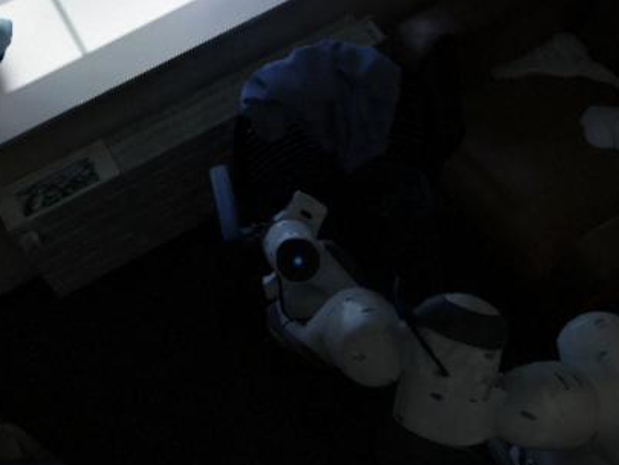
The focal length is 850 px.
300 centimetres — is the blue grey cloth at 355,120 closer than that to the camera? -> Yes.
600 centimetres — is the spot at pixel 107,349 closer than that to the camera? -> Yes.
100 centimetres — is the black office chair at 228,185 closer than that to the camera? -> No.
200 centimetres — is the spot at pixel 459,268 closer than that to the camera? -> No.
